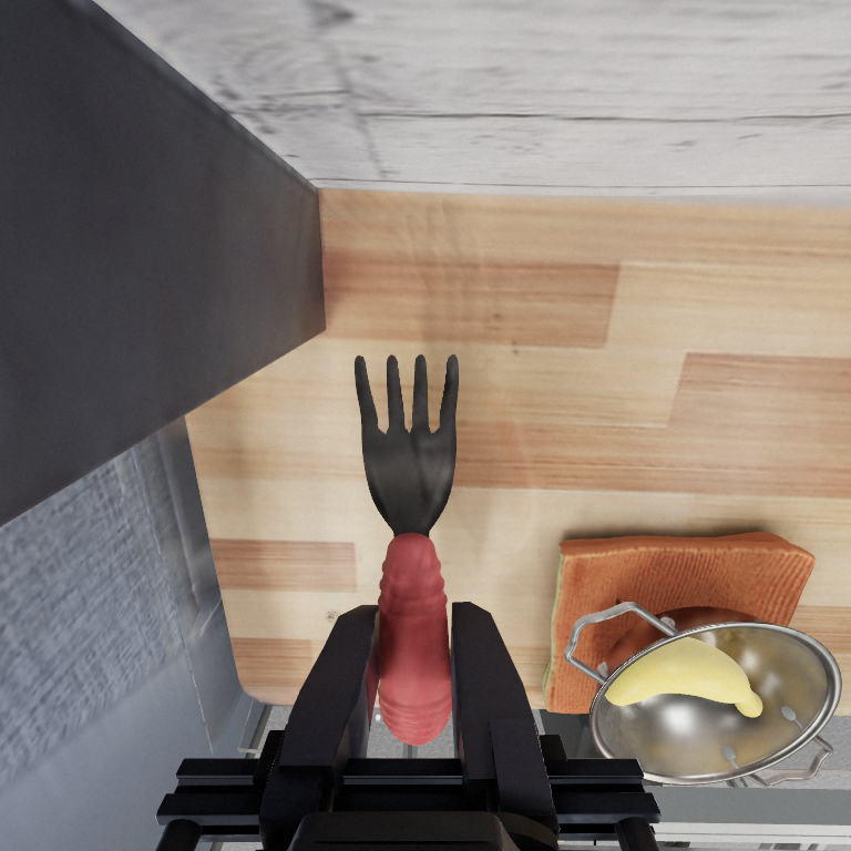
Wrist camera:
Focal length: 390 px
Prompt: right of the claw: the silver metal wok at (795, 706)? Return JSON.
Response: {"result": true}

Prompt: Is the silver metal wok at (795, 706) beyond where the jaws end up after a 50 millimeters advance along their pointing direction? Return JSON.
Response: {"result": false}

